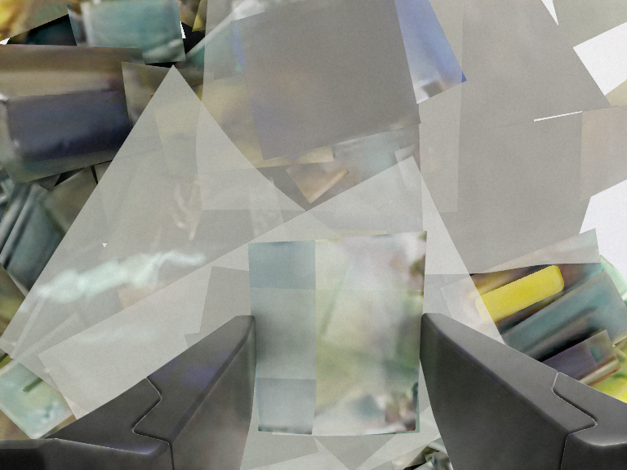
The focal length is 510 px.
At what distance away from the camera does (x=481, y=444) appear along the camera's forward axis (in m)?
0.079

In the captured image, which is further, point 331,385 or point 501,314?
point 501,314

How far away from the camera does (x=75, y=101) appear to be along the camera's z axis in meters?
0.136

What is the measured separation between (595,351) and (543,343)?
0.060 ft

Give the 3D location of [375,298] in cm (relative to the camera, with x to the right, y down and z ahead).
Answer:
(1.3, 1.3, 10.7)

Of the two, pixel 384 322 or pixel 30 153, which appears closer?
pixel 384 322

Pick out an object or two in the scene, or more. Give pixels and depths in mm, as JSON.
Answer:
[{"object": "grey-green flat rectangle", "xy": [347, 339], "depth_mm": 108}]

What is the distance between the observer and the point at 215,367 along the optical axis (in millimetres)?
78

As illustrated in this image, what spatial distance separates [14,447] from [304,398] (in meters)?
0.082

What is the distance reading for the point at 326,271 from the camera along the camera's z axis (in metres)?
0.105

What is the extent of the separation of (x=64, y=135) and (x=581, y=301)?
160 mm

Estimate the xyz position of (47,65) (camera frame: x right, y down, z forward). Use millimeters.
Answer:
(-70, -45, 133)

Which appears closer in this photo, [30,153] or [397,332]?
[397,332]

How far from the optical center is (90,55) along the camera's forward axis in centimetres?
13.4

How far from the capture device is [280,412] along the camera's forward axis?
11.2 cm

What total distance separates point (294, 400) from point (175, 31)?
0.101 metres

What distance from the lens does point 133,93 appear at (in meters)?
0.135

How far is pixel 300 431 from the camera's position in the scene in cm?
11.3
